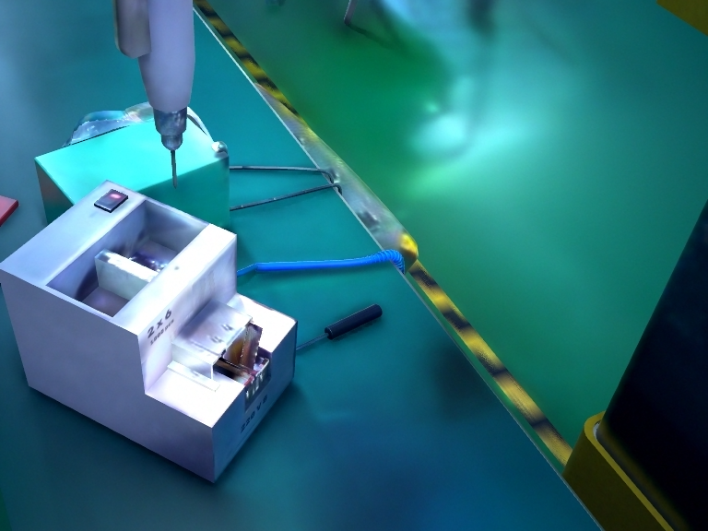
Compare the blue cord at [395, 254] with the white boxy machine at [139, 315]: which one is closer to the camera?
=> The white boxy machine
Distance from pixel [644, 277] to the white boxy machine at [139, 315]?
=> 1697 mm
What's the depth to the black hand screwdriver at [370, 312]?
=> 797 mm
